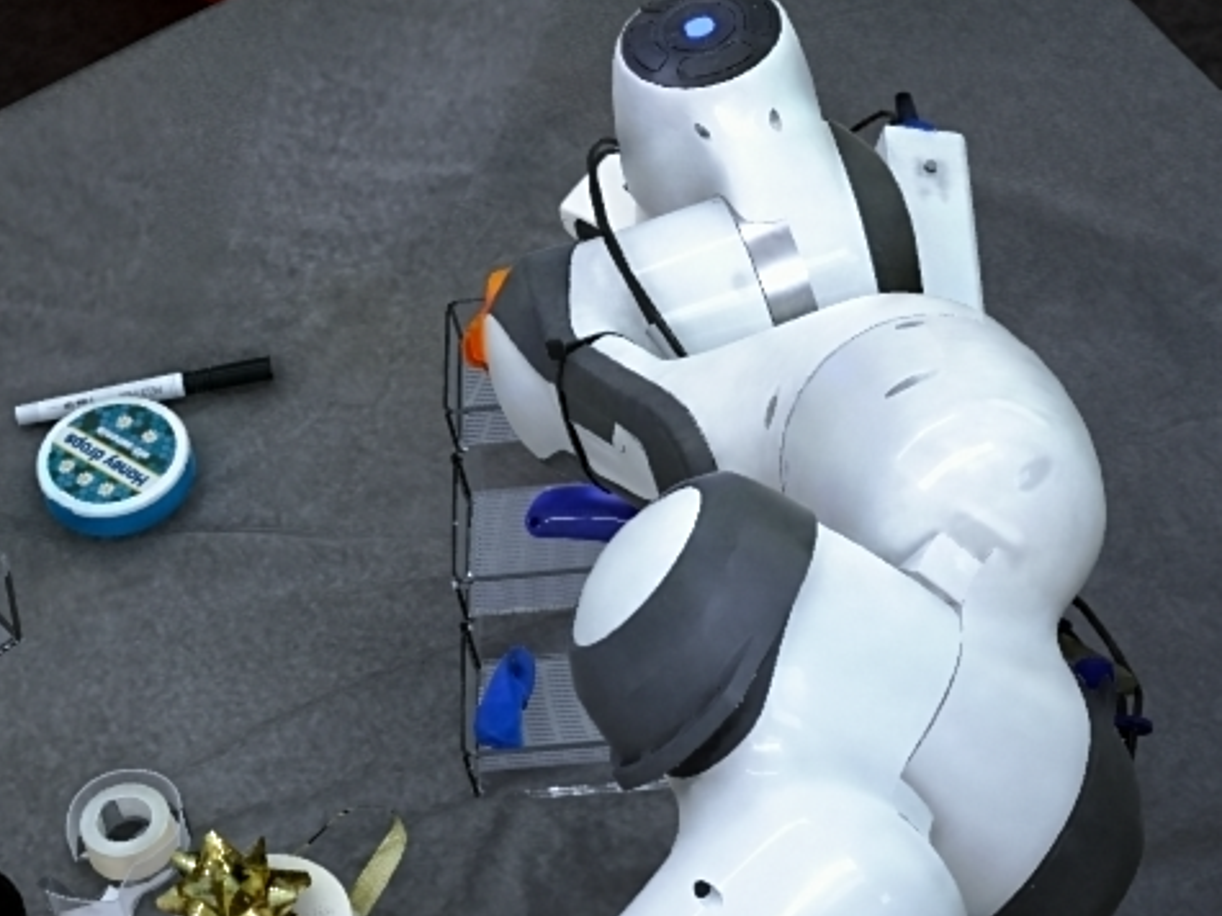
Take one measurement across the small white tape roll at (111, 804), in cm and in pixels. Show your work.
Physical size: about 5.5 cm
Edges: (67, 826), (169, 877)
Size in pixels = sqrt((169 - 67)^2 + (877 - 826)^2) = 114 px
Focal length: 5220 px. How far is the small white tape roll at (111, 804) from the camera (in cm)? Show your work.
Depth = focal length * physical size / size in pixels = 5220 * 5.5 / 114 = 251.8 cm
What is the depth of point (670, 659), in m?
1.76
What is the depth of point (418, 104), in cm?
278.9
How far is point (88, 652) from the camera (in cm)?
257.1
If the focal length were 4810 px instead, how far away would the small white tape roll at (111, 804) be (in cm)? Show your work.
Depth = focal length * physical size / size in pixels = 4810 * 5.5 / 114 = 232.1 cm
